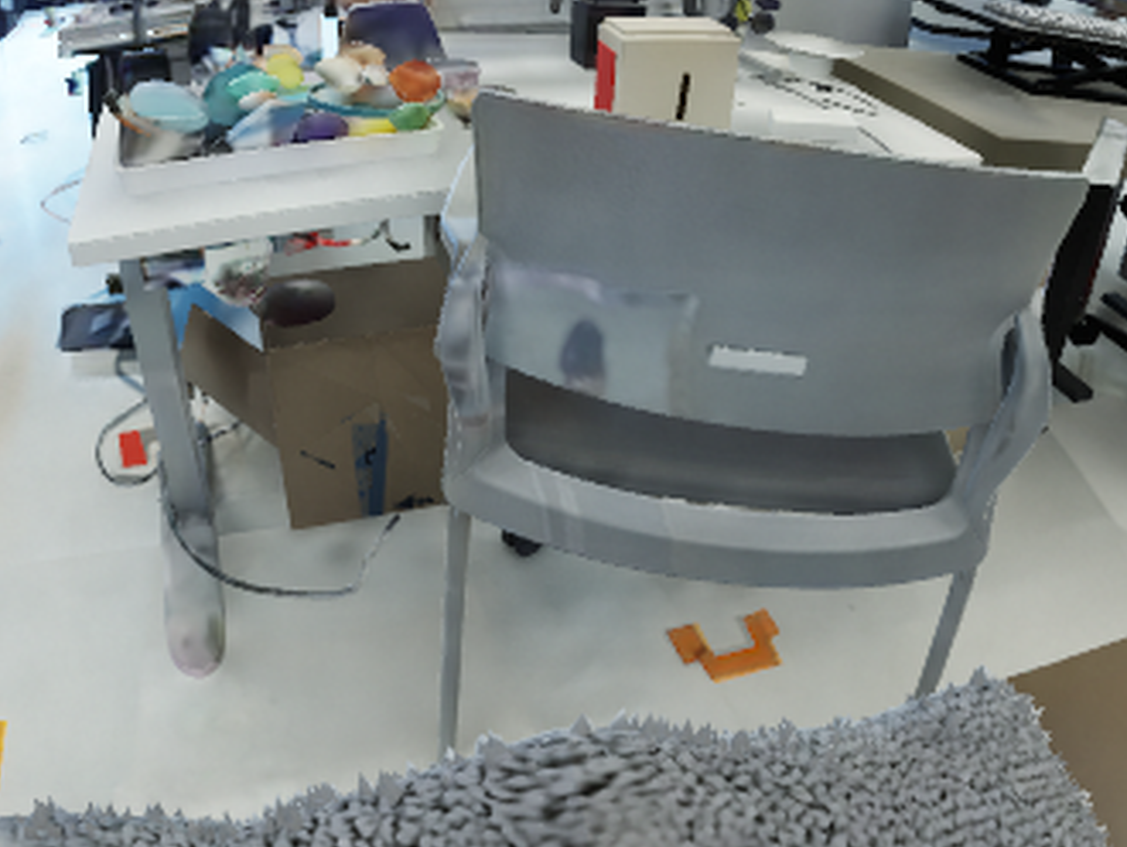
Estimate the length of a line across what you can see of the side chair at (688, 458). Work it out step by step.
Actual size ≈ 48.3 cm
Edges: (448, 424), (996, 503)
Size in pixels = √((996 − 448)² + (503 − 424)²) = 554 px
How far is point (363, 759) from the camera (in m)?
1.109
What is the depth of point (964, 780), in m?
0.119
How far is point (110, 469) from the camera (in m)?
1.541
